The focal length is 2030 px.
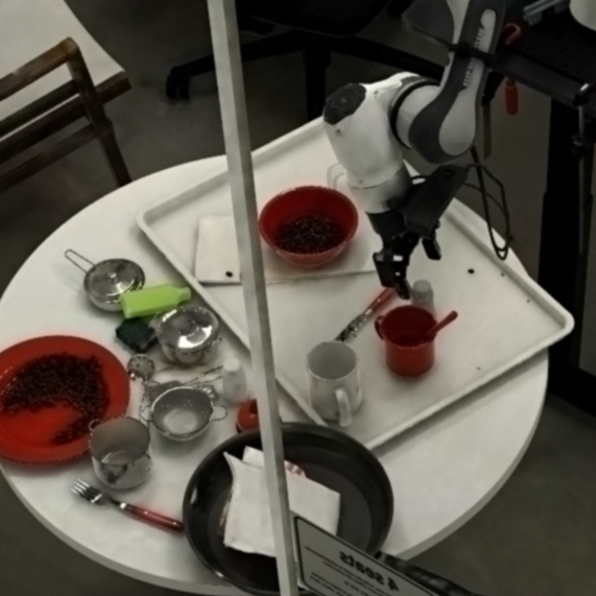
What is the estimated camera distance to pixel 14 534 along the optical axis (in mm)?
3941

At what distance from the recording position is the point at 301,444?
3.100m

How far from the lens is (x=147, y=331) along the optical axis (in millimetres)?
3280

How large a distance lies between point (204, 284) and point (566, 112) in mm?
703

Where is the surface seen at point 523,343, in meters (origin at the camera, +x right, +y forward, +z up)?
(0.356, 3.230, -0.072)

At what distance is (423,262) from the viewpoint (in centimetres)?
335.9

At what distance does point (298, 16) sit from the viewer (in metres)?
4.266

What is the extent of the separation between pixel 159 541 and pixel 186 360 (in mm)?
336

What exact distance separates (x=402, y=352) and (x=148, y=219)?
21.99 inches

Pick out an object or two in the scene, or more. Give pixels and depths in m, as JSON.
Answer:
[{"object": "guest chair", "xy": [6, 53], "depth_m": 4.309}, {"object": "large red plate", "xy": [6, 442], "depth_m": 3.148}]

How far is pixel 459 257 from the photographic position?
3.362m

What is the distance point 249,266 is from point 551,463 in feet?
7.010

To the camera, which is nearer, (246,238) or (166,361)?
(246,238)

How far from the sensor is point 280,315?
129.97 inches

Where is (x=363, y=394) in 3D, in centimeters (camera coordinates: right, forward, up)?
(10.2, 318.3, -15.0)

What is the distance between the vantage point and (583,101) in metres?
3.294

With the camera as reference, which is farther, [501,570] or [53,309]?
[501,570]
